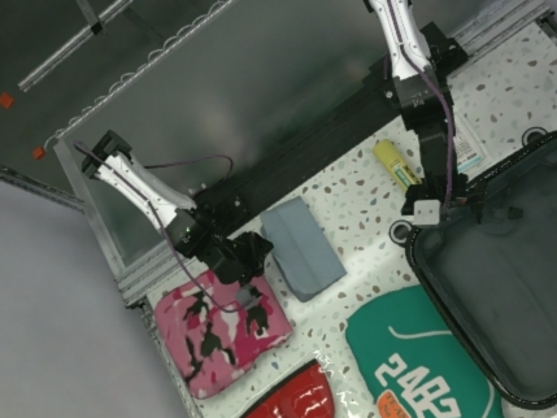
The camera is separated from the blue grey folded cloth at [305, 255] by 1.63 m.
The image puts the yellow bottle at [407, 173] at a depth of 1.59 m.
The estimated depth of the point at [309, 351] from the camera is 1.60 m.
Along the camera's viewing axis, the point at [146, 414] is 1.55 m out.
Out of the point at [17, 227] and the point at [60, 155], the one further from the camera is the point at [60, 155].
